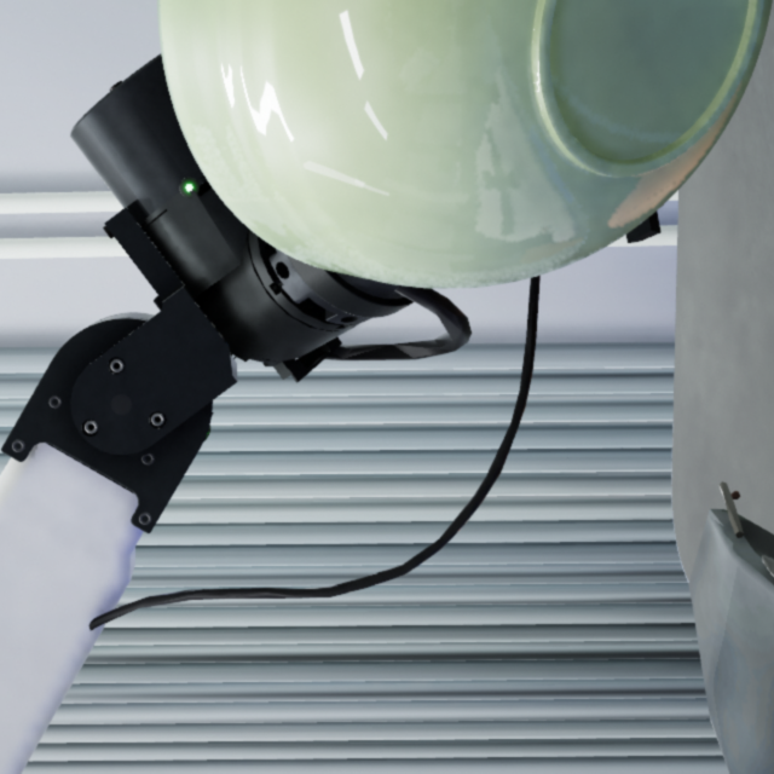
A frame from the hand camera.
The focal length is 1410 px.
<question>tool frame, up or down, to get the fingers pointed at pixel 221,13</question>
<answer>up</answer>
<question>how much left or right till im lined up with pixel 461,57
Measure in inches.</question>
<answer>right 1.4 in</answer>
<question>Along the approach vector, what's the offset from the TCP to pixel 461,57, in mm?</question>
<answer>154 mm</answer>
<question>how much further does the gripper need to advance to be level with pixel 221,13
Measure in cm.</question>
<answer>17.5 cm</answer>
